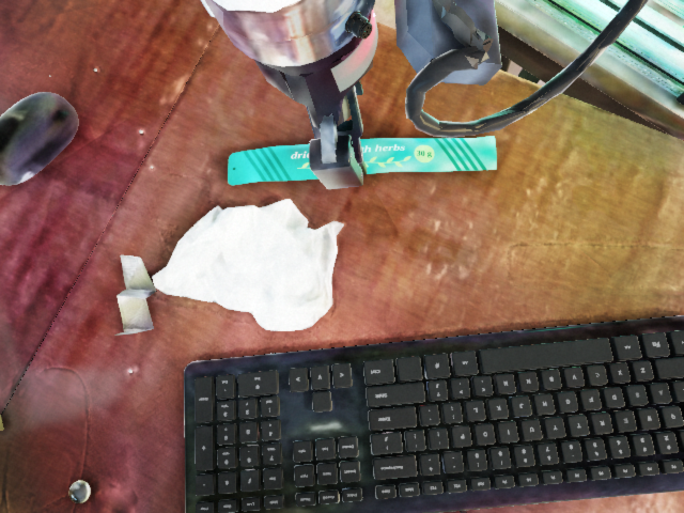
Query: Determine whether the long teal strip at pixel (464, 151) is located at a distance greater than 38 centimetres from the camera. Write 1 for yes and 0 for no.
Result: 1
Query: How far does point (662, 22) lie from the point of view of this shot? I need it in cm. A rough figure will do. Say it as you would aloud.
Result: Fifty-two centimetres.
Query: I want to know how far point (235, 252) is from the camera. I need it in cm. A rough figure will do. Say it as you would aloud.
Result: Fifty-one centimetres.
